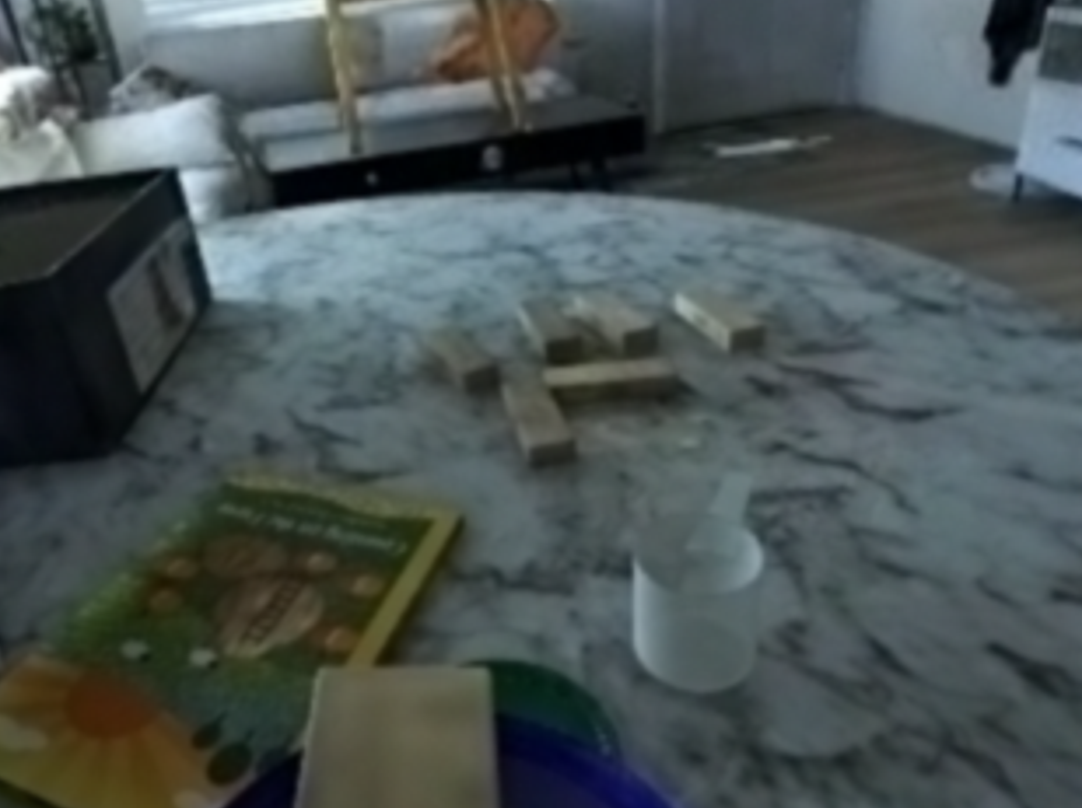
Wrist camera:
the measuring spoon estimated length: 6.6 centimetres
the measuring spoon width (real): 4.3 centimetres
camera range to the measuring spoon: 29.4 centimetres
